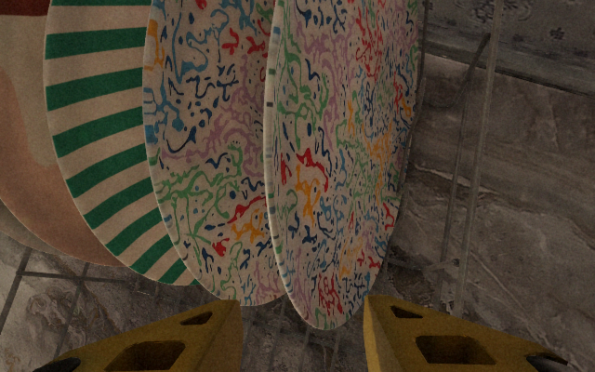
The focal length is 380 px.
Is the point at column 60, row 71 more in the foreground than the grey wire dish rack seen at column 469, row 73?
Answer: Yes.
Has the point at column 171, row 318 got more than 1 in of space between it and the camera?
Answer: Yes.
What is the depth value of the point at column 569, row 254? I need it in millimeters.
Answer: 292 mm.
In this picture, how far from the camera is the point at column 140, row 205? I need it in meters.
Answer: 0.212 m.
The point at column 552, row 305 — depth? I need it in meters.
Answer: 0.286 m.
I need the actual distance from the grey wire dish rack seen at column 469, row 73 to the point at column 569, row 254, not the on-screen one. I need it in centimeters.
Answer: 15.9 cm.
